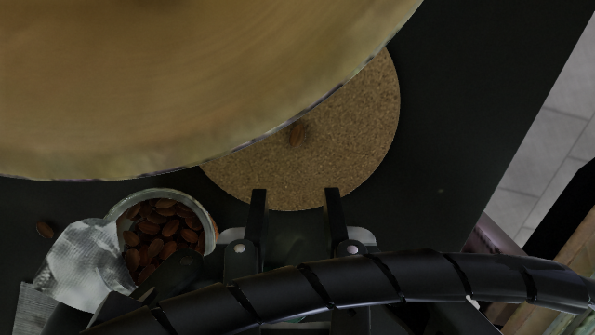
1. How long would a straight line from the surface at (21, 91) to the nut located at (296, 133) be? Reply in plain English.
Roughly 17.4 cm.
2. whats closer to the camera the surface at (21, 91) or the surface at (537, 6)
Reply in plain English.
It's the surface at (21, 91).
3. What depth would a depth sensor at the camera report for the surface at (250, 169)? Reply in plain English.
I'd say 29.0 cm.
